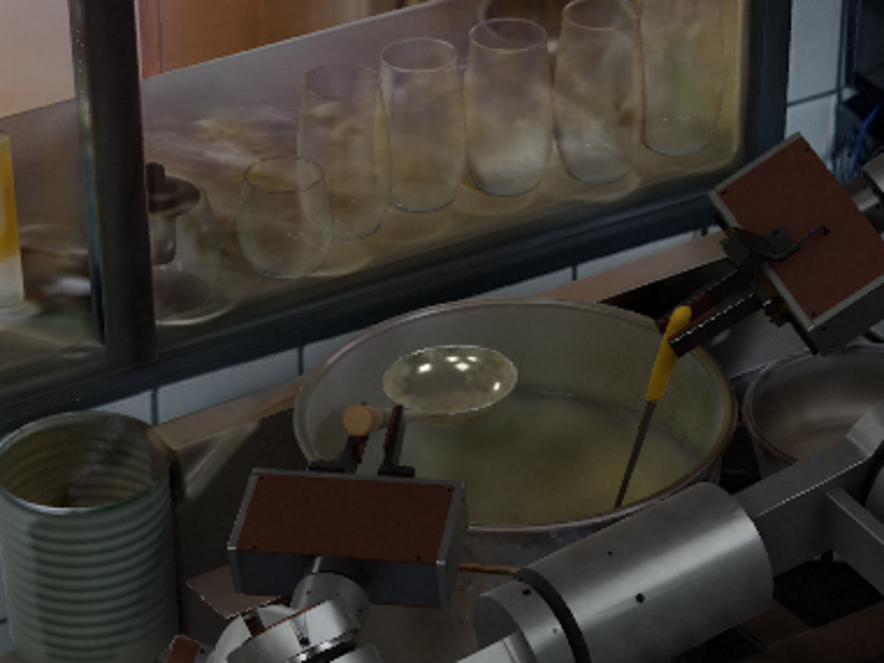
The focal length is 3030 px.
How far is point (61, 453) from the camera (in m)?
2.71
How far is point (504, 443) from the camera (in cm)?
260.1
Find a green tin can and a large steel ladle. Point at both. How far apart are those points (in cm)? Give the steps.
Green tin can: at (93, 550), depth ≈ 258.1 cm
Large steel ladle: at (472, 392), depth ≈ 249.7 cm
Offset across the image ≈ 34.4 cm
Depth offset = 258.1 - 249.7 = 8.4 cm
Total distance = √(offset across the image² + depth offset²) = √(34.4² + 8.4²) = 35.4 cm
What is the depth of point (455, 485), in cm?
210.1
